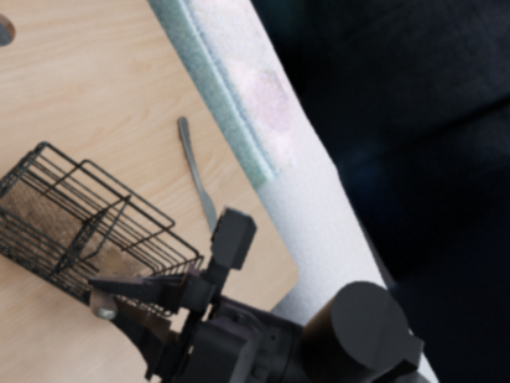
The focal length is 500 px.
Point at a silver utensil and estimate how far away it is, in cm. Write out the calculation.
Pixel: (107, 306)
Endpoints: (90, 300), (117, 309)
Size in pixels = √((117 - 90)² + (309 - 300)²) = 28 px
Physical size ≈ 1.9 cm
Distance = focal length · physical size / size in pixels = 500 · 1.9 / 28 = 33.9 cm
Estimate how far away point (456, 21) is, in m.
1.320
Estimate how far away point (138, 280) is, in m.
0.380
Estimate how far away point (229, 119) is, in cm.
169.6
